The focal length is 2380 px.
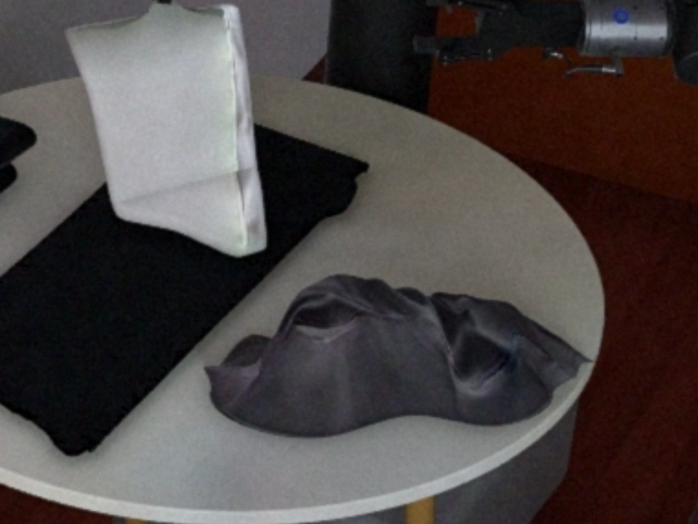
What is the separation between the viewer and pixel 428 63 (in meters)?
2.840

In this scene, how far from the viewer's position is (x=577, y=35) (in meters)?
2.230

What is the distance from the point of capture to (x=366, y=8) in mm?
2766

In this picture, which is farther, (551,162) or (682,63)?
(551,162)

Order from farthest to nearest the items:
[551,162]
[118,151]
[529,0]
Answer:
1. [551,162]
2. [118,151]
3. [529,0]

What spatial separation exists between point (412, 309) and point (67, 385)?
0.335 meters

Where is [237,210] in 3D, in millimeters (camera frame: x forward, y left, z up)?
(2465, 115, 53)

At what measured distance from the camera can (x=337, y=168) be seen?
2626mm

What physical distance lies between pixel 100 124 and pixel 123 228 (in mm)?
124

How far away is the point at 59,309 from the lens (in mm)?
2358

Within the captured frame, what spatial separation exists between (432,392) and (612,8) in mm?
402

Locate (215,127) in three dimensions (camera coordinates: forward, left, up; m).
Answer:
(2.458, 0.138, 0.138)

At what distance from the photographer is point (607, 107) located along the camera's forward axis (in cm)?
410.1

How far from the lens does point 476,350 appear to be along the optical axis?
227.2 centimetres

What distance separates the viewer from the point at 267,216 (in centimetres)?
253.4

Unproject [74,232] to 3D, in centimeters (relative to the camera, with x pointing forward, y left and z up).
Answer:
(247.6, 28.5, 3.1)

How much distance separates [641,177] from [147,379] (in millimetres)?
2009

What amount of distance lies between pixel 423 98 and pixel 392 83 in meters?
0.061

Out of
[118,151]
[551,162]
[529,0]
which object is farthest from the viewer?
[551,162]

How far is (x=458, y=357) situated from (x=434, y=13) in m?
0.660

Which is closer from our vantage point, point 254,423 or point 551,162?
point 254,423

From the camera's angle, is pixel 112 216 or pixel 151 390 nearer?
pixel 151 390

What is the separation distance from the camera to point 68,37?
2.404 m
